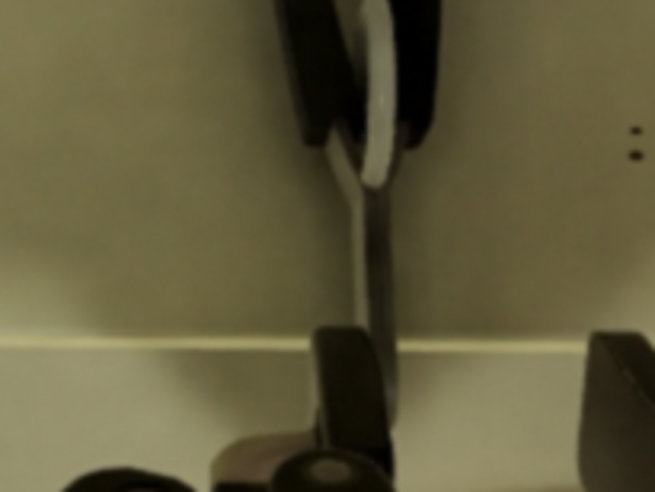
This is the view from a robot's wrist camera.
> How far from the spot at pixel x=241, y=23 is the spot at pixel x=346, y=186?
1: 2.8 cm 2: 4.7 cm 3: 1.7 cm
2
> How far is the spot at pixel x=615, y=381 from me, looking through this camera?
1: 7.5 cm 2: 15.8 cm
2
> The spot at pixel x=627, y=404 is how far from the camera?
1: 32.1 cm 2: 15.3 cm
2
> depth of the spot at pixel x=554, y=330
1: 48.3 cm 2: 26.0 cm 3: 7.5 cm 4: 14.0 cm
2
